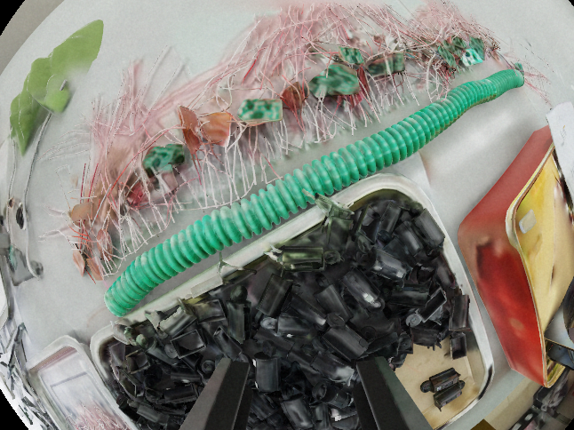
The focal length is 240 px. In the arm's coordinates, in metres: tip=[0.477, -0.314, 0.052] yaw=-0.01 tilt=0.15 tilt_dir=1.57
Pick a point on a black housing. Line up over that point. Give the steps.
Black housing: pixel (270, 380)
Spot straight below the gripper: (301, 332)
Gap right in the image: about -0.019 m
Gap up in the image: about -0.030 m
Image right, in the arm's axes = (cos(yaw), sin(yaw)) = (cos(-0.01), sin(-0.01)) = (1.000, -0.010)
Image up, in the arm's axes = (-sin(yaw), cos(yaw)) = (0.010, 1.000)
Move = gap right * image right + gap up * image up = -0.019 * (1.000, -0.010) + (-0.030) * (0.010, 1.000) = (-0.019, -0.030) m
Target = tip + move = (0.477, -0.314) + (-0.019, -0.030) = (0.458, -0.344) m
Distance to move = sqrt((-0.019)^2 + (-0.030)^2) = 0.036 m
Already lined up (within 0.02 m)? 0.036 >= 0.02, so no
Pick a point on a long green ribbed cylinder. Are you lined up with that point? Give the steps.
Long green ribbed cylinder: pixel (340, 78)
Spot straight below the gripper: (301, 332)
Gap right in the image: about 0.031 m
Gap up in the image: about 0.182 m
Image right, in the arm's axes = (cos(yaw), sin(yaw)) = (cos(-0.01), sin(-0.01)) = (1.000, -0.010)
Image up, in the arm's axes = (-sin(yaw), cos(yaw)) = (0.010, 1.000)
Move = gap right * image right + gap up * image up = 0.031 * (1.000, -0.010) + 0.182 * (0.010, 1.000) = (0.033, 0.182) m
Target = tip + move = (0.477, -0.314) + (0.033, 0.182) = (0.510, -0.132) m
Distance to move = sqrt(0.033^2 + 0.182^2) = 0.185 m
Lined up (within 0.02 m)? 0.185 >= 0.02, so no
